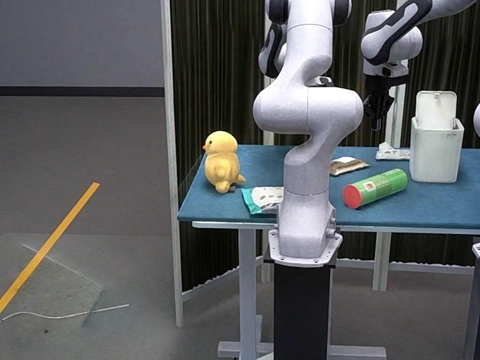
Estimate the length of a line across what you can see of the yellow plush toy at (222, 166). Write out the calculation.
Actual size ≈ 17.6 cm
Opposite edges: (214, 132), (228, 189)
Apparent size = √((228 − 214)² + (189 − 132)²) = 59 px
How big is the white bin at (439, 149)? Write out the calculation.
Actual size ≈ 28.3 cm
Opposite edges: (434, 182), (439, 91)
Apparent size = √((439 − 434)² + (182 − 91)²) = 91 px
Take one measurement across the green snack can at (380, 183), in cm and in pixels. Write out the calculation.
Actual size ≈ 6.5 cm
Opposite edges: (377, 175), (385, 196)
Apparent size = √((385 − 377)² + (196 − 175)²) = 22 px
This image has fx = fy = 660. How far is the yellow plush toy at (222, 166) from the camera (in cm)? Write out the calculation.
Depth = focal length × actual size ÷ apparent size = 660 × 17.6 ÷ 59 = 196.9 cm
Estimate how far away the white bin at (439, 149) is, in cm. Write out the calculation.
Depth = focal length × actual size ÷ apparent size = 660 × 28.3 ÷ 91 = 205.3 cm
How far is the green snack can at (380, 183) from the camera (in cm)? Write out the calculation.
Depth = focal length × actual size ÷ apparent size = 660 × 6.5 ÷ 22 = 195.0 cm
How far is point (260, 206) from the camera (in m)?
1.80
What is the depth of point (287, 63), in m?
1.56
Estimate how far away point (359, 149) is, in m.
2.31
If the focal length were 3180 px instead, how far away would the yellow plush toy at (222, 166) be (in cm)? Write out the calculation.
Depth = focal length × actual size ÷ apparent size = 3180 × 17.6 ÷ 59 = 948.6 cm
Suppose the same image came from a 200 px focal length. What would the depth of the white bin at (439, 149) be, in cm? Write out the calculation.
Depth = focal length × actual size ÷ apparent size = 200 × 28.3 ÷ 91 = 62.2 cm
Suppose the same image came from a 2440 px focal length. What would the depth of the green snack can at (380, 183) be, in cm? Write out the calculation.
Depth = focal length × actual size ÷ apparent size = 2440 × 6.5 ÷ 22 = 720.9 cm
